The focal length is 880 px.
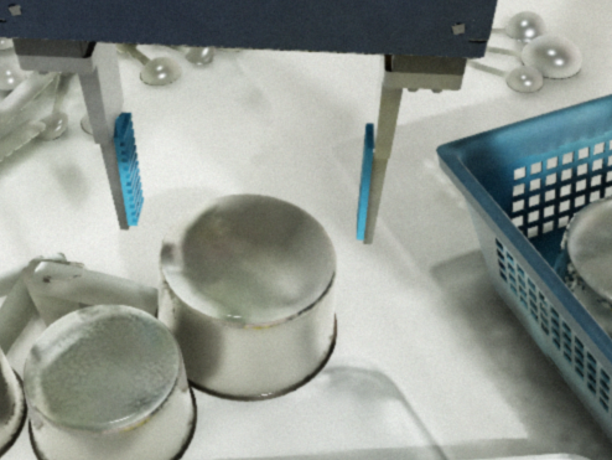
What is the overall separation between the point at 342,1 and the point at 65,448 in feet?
0.659

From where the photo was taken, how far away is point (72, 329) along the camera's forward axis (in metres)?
0.362

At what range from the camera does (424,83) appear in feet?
0.967

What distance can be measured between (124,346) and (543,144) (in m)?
0.215

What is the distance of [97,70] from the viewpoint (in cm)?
30.4

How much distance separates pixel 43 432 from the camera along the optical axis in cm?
34.3

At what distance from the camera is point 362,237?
361mm

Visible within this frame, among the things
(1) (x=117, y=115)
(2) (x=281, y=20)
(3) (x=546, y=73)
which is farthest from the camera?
(3) (x=546, y=73)

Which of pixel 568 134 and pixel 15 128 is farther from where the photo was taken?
pixel 15 128

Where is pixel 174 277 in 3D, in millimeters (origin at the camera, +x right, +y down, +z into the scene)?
(-56, 20, 371)

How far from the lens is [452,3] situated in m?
0.271

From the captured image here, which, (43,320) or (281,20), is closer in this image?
(281,20)

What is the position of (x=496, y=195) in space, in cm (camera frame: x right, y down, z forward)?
(8.9, -1.6, 42.1)

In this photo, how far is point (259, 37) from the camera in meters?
0.283

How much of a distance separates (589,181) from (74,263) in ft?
0.856

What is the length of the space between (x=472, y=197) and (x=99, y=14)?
0.179 metres

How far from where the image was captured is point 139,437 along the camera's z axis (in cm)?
34.1
